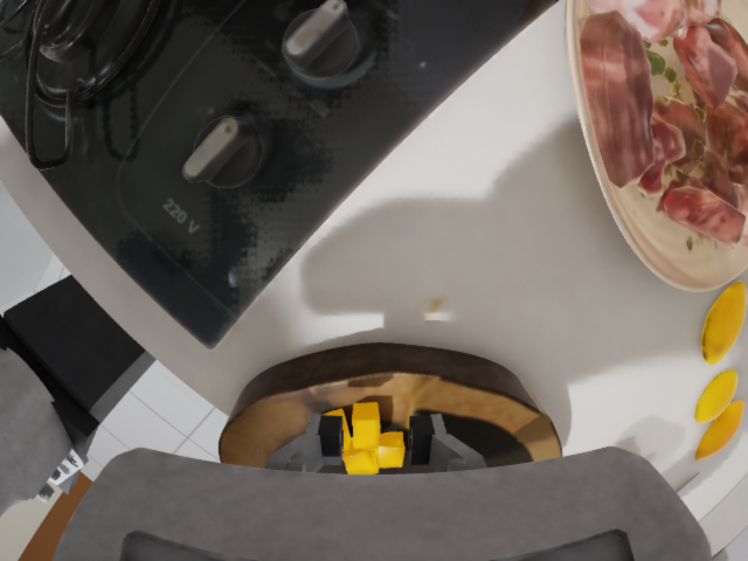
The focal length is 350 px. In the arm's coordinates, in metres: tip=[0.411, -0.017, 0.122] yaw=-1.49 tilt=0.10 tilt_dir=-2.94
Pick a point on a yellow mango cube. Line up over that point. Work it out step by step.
Yellow mango cube: pixel (365, 434)
Where the gripper would land: (375, 390)
Gap right in the image ≈ -0.006 m
Gap up in the image ≈ -0.019 m
Image right, in the arm's axes = (cos(yaw), sin(yaw)) = (cos(-1.49), sin(-1.49)) = (0.081, -0.997)
Image up, in the arm's axes = (-sin(yaw), cos(yaw)) = (0.997, 0.081)
Move = gap right · image right + gap up · image up = -0.006 · (0.081, -0.997) + (-0.019) · (0.997, 0.081) = (-0.019, 0.004) m
New position = tip + move = (0.411, -0.017) + (-0.019, 0.004) = (0.392, -0.013) m
Length of the move = √((-0.019)² + 0.004²) = 0.019 m
Already lined up (within 0.02 m)? 0.019 < 0.02, so yes
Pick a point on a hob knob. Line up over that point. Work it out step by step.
Hob knob: pixel (307, 35)
Where the gripper would land: (375, 390)
Gap right in the image ≈ -0.029 m
Gap up in the image ≈ 0.173 m
Image right, in the arm's axes = (cos(yaw), sin(yaw)) = (cos(-1.49), sin(-1.49)) = (0.081, -0.997)
Image up, in the arm's axes = (-sin(yaw), cos(yaw)) = (0.997, 0.081)
Move = gap right · image right + gap up · image up = -0.029 · (0.081, -0.997) + 0.173 · (0.997, 0.081) = (0.170, 0.043) m
New position = tip + move = (0.411, -0.017) + (0.170, 0.043) = (0.581, 0.026) m
Length of the move = √(0.170² + 0.043²) = 0.175 m
Already lined up (within 0.02 m)? 0.175 ≥ 0.02, so no
